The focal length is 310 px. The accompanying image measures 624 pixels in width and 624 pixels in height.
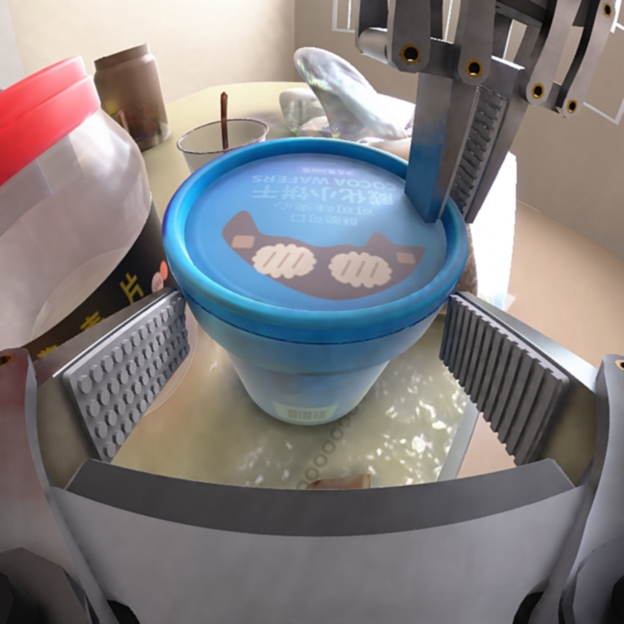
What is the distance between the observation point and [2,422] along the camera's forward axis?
20 mm

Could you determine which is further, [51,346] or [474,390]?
[51,346]

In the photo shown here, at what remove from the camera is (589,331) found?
3.814ft

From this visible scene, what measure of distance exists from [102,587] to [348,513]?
2.1cm

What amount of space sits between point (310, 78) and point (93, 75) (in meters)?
1.500

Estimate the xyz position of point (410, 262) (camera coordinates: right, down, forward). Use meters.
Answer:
(0.033, -0.016, 0.101)

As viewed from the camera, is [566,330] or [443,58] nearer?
[443,58]

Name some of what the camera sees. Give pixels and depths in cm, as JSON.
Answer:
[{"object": "blue round lid", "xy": [335, 210], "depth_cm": 11.5}, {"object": "blue tub", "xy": [314, 387], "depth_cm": 12.5}, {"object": "large clear jar", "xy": [50, 111], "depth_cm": 6.6}]

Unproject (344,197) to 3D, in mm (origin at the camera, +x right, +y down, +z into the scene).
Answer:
(13, -47, 121)

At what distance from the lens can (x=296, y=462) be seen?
0.176 meters

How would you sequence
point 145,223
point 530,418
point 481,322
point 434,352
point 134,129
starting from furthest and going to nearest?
point 134,129 → point 434,352 → point 145,223 → point 481,322 → point 530,418

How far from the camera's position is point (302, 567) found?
17 millimetres

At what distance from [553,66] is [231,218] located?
0.416ft

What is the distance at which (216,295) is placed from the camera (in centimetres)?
8.0

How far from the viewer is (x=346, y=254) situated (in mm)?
101

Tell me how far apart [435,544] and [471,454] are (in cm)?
109.6

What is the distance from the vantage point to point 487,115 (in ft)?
0.268

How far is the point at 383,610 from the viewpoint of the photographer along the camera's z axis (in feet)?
0.044
